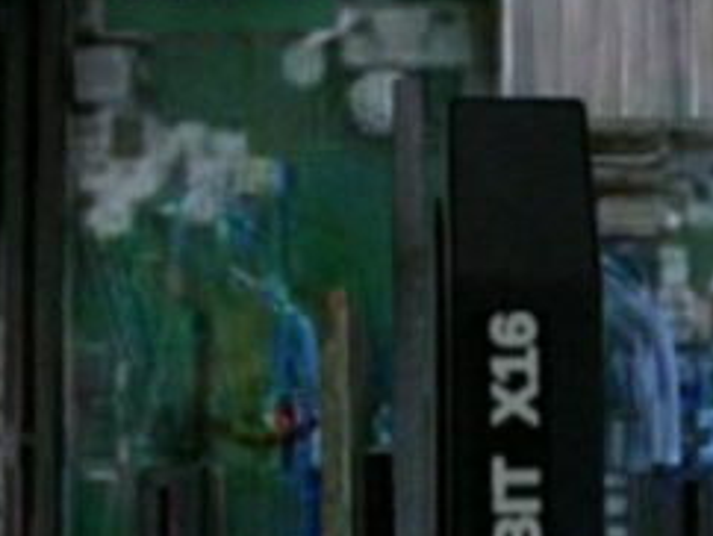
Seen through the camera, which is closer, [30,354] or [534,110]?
[534,110]

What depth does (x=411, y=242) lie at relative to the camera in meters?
0.07

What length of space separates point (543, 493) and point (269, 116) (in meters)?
0.10

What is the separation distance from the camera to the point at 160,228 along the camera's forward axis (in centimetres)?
16.1

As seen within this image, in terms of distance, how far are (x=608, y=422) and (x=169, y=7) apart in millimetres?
77

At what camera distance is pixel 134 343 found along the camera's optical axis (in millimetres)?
159

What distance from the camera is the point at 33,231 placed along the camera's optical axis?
158mm

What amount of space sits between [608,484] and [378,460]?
8.2 centimetres

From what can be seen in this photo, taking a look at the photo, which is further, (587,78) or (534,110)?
(587,78)

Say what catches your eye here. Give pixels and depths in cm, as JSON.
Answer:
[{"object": "gpu", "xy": [514, 522], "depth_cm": 6.6}]

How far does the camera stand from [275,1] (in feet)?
0.54

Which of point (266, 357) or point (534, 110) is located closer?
point (534, 110)

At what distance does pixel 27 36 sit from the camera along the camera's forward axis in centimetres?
15.9

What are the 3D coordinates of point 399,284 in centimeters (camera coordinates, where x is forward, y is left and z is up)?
(6.8, -0.2, -0.1)

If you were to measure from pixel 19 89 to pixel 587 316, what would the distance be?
0.353 feet

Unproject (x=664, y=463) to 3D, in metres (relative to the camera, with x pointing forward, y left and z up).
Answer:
(0.144, -0.036, -0.023)

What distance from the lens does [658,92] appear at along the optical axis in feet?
0.49

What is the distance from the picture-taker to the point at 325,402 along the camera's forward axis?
0.218ft
